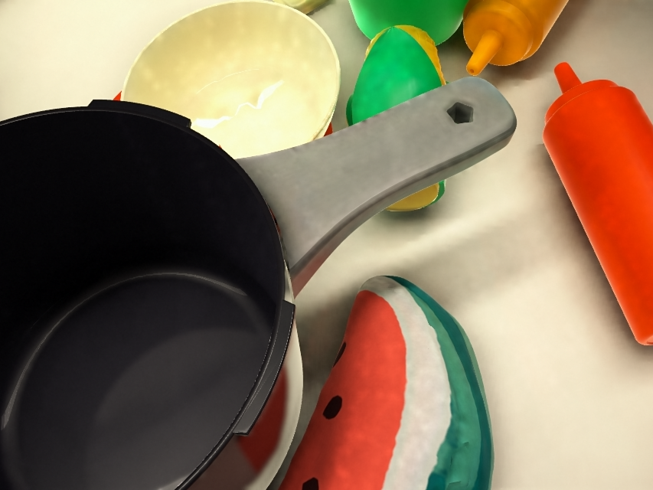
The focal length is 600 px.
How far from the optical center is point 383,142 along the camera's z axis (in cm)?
15.5

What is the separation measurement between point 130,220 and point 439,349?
113mm

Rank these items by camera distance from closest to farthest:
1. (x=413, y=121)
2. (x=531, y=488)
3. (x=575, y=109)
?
(x=413, y=121) < (x=531, y=488) < (x=575, y=109)

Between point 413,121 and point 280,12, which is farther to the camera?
point 280,12

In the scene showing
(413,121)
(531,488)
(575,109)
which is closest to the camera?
(413,121)

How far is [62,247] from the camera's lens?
206 mm

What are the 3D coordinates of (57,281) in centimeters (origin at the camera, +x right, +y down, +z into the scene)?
(-9.7, 1.3, 21.6)

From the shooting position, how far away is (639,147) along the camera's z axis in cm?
19.9

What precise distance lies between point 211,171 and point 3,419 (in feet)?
0.381

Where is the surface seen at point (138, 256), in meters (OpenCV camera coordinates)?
(-0.070, 0.004, 0.225)

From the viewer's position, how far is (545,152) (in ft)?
0.796

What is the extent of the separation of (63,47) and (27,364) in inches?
6.04

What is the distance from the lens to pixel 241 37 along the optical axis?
0.245 meters

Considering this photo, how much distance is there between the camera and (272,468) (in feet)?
0.556

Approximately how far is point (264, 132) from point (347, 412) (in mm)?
132

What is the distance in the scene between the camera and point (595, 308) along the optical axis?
0.212 metres

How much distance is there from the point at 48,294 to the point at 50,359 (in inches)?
0.91

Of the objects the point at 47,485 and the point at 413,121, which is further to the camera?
the point at 47,485

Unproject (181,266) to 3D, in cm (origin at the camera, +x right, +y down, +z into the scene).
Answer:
(-5.4, 0.8, 22.5)

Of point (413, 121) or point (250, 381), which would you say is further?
point (250, 381)

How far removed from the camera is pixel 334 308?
217mm

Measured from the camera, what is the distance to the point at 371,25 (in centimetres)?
26.1

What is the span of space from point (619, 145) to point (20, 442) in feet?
0.732
